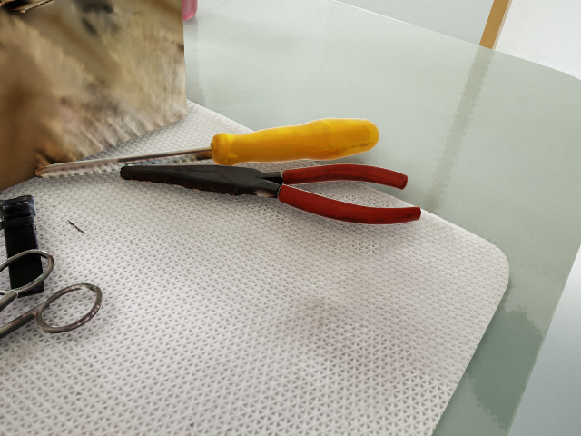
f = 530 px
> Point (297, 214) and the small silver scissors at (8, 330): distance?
5.7 inches
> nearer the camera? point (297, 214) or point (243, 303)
Point (243, 303)
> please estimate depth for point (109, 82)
11.6 inches
